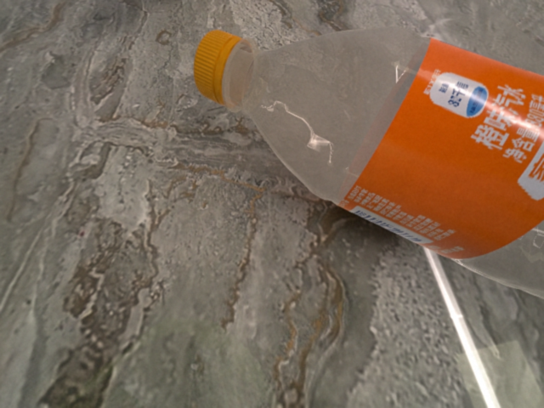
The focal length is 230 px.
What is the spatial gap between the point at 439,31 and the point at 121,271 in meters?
0.260

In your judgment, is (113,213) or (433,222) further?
(113,213)

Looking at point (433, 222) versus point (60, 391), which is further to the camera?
point (60, 391)

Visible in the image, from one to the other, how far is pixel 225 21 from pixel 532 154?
0.645ft

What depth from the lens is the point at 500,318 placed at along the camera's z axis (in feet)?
0.360

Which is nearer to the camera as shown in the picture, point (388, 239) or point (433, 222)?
point (433, 222)

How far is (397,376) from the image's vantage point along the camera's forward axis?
0.340ft

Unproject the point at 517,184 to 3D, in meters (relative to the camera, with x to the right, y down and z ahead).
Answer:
(0.067, -0.005, 0.062)

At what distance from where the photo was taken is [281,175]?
13.4cm

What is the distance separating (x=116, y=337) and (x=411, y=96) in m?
0.156

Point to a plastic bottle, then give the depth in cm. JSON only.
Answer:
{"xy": [412, 170], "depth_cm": 6.9}

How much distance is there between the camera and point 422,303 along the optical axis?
0.368ft

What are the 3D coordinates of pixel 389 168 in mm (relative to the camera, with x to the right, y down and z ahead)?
(37, -11, 71)

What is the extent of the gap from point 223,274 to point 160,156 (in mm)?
81

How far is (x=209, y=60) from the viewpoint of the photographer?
9.8cm

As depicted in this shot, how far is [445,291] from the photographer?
11.4 cm

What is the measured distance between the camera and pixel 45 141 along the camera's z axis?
14.4cm

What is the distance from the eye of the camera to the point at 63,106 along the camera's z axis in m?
0.151
